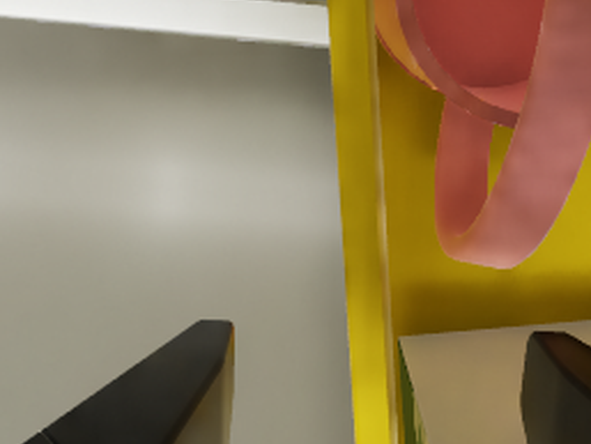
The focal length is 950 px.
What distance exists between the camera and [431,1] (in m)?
0.205

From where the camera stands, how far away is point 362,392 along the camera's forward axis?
14.1 cm

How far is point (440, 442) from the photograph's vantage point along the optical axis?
0.177 metres

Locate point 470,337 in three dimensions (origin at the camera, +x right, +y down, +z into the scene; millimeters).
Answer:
(41, 27, 223)

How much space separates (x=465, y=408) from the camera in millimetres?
189

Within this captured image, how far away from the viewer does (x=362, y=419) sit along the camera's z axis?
142mm

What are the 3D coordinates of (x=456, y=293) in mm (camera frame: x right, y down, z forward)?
(38, 17, 225)

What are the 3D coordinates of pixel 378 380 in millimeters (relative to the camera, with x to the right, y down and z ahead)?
(12, 23, 141)

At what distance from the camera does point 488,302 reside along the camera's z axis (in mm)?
226

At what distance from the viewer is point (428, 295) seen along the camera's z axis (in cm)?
22.5

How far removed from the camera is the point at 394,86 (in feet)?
0.696

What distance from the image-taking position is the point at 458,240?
0.163 m
